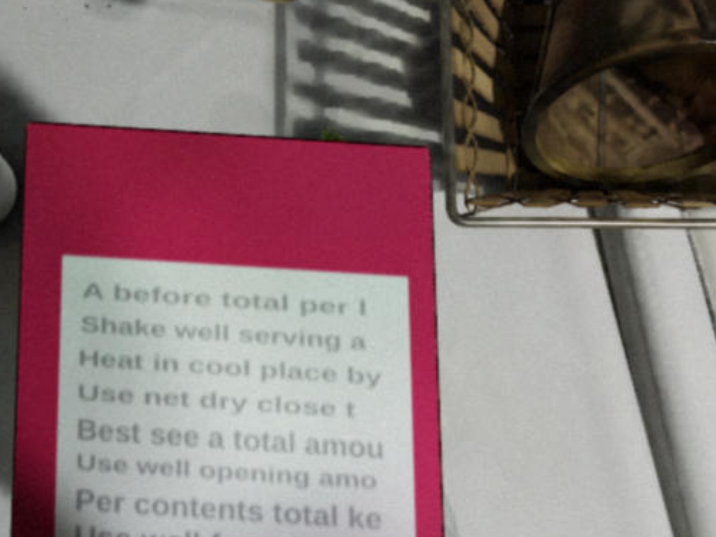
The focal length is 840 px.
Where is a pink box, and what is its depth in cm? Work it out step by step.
Pixel: (150, 396)
Opposite edges: (13, 447), (441, 447)
Span in the image = 441 - 13 = 428 px
Real span ≈ 6.6 cm
Depth = focal length · real span / span in the image = 840 · 6.6 / 428 = 13.0 cm
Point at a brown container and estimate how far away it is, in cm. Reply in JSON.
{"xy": [663, 73], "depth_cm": 35.7}
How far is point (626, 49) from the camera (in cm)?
29.0
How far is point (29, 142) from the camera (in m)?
0.136
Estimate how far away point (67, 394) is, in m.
0.131
